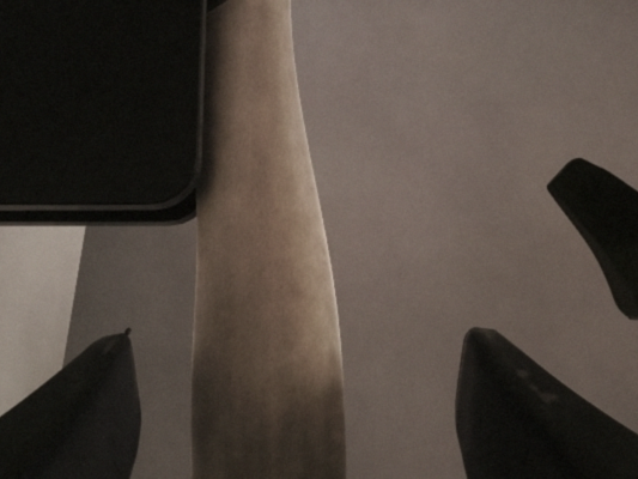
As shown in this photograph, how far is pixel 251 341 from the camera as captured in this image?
0.386ft

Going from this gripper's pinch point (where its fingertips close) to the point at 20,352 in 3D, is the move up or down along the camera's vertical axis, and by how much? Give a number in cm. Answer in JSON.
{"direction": "down", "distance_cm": 3.3}

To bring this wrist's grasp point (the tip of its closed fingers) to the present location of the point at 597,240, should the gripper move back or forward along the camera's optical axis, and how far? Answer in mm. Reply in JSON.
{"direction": "forward", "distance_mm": 171}

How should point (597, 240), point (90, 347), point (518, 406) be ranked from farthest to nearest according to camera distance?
point (597, 240), point (90, 347), point (518, 406)

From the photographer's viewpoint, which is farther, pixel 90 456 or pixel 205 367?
pixel 205 367

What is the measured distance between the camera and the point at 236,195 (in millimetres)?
124

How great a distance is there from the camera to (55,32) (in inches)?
5.00

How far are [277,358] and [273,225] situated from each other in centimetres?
2.4

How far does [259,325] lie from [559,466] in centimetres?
5.7

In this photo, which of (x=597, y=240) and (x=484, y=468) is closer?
(x=484, y=468)

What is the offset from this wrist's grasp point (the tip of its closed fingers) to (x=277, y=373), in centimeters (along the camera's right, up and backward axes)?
(-0.4, 0.1, 0.8)

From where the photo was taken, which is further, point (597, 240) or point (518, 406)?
point (597, 240)

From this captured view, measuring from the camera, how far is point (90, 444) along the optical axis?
0.096m

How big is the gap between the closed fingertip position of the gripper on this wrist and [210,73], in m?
0.061

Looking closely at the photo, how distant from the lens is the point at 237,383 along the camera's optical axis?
0.117 metres

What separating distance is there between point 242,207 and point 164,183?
15 millimetres

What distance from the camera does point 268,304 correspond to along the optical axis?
119mm

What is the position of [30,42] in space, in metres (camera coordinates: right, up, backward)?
(-0.057, 0.039, -0.126)

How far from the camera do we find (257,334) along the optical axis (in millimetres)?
118

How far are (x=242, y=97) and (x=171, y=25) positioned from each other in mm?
20

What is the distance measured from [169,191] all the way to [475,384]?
64mm

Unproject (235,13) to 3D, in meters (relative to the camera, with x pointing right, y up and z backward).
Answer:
(-0.017, 0.046, -0.133)

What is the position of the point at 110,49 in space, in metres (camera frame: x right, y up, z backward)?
(-0.041, 0.037, -0.126)

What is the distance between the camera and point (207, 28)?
0.438 feet

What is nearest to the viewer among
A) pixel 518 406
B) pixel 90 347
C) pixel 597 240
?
pixel 518 406

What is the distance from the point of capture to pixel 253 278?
12.0cm

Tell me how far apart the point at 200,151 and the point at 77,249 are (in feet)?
1.033
